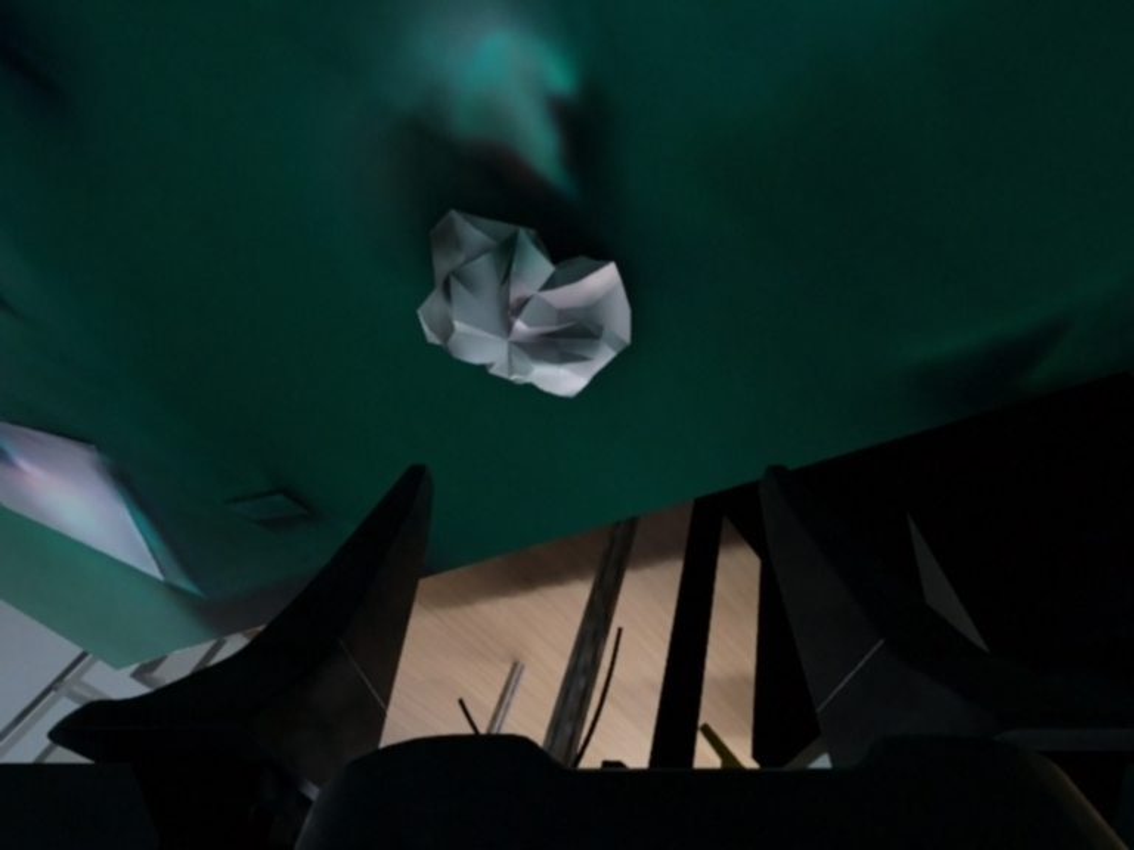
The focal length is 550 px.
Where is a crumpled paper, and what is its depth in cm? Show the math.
Location: (582, 326)
Opposite edges: (434, 268), (624, 347)
Apparent size = sqrt((624 - 434)**2 + (347 - 268)**2) = 206 px
Physical size ~ 8.2 cm
Depth = focal length * physical size / apparent size = 550 * 8.2 / 206 = 21.9 cm
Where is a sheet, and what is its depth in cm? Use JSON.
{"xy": [58, 477], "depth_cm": 50.8}
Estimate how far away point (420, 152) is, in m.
0.215
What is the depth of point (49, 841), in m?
0.063
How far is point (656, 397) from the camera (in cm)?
25.5
